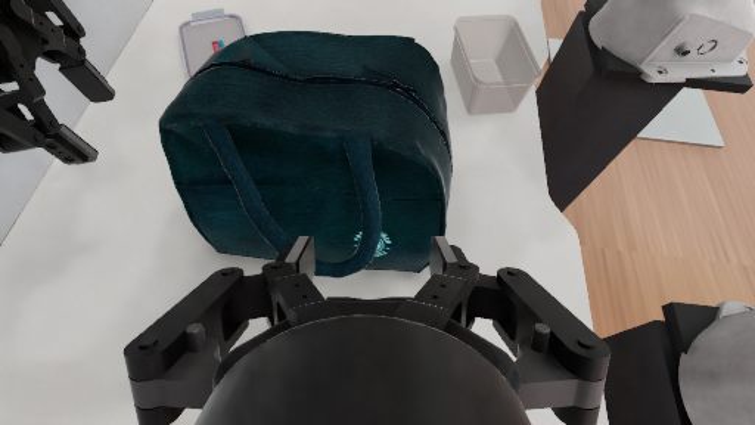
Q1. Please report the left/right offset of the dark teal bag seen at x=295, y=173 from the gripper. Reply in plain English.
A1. Compared with the fingertips, the dark teal bag seen at x=295, y=173 sits off to the side by 58 mm left.

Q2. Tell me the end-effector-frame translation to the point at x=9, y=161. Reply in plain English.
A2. The fingertips will meet the point at x=9, y=161 after a gripper-frame move of 368 mm left, 19 mm up and 200 mm forward.

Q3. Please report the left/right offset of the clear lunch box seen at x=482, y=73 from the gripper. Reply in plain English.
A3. Compared with the fingertips, the clear lunch box seen at x=482, y=73 sits off to the side by 150 mm right.

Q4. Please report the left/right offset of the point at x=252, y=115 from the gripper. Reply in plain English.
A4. Compared with the fingertips, the point at x=252, y=115 sits off to the side by 79 mm left.

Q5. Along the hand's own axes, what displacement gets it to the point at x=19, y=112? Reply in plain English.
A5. The fingertips will meet the point at x=19, y=112 after a gripper-frame move of 245 mm left, 70 mm up and 86 mm forward.

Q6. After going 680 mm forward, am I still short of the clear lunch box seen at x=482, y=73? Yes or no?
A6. No

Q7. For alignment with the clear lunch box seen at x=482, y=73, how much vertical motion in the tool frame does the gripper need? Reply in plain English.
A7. To bring the jaws onto the clear lunch box seen at x=482, y=73 vertically in the wrist view, the gripper should travel 114 mm up.

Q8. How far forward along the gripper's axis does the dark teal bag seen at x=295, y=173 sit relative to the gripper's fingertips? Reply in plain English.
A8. Projected onto the approach axis, the distance from the fingertips to the dark teal bag seen at x=295, y=173 comes to 94 mm.

